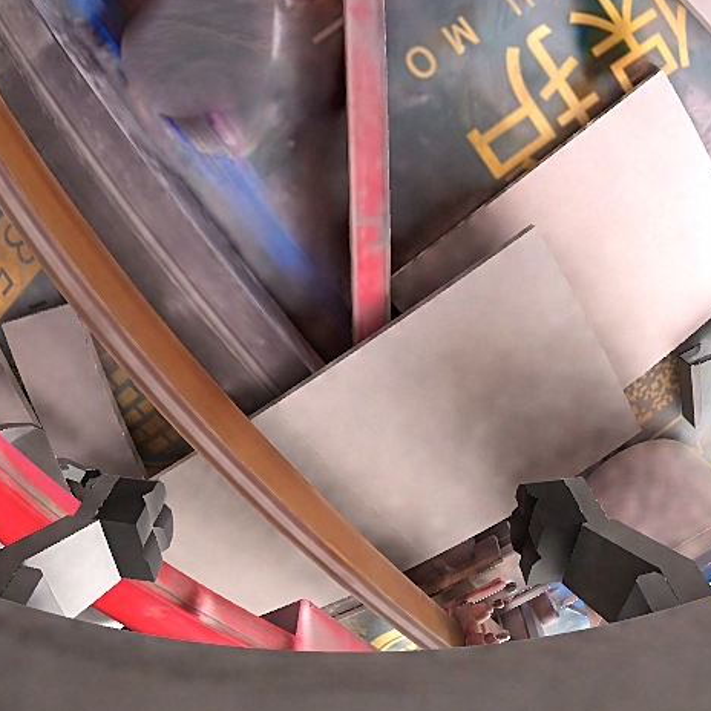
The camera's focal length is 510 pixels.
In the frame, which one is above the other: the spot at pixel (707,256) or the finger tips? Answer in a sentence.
In the frame, the spot at pixel (707,256) is above the finger tips.
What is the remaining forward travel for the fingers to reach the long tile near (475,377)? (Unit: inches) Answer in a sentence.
Moving straight along its axis, the tool tip reaches the level of the long tile near (475,377) after 10.0 inches.
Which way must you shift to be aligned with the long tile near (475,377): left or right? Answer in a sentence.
Horizontally, the long tile near (475,377) is offset from the gripper to the right.
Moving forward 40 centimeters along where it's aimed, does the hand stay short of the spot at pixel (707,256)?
No.
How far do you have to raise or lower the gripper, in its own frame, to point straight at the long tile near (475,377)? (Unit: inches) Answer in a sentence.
The TCP, moving up or down in gripper coordinates to center on the long tile near (475,377), needs to go 3.8 inches down.
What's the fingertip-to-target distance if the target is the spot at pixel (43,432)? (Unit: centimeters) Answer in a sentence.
Measured at the fingertips, my distance to the spot at pixel (43,432) is 41.2 centimeters.
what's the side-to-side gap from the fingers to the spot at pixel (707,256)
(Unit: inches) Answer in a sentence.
Relative to the jaws, the side-to-side position of the spot at pixel (707,256) is 12.9 inches right.
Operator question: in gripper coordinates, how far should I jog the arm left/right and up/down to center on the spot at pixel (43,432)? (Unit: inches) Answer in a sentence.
In the gripper's own frame, pointing the fingers straight at the spot at pixel (43,432) calls for a shift of 11.0 inches left and 6.5 inches down.
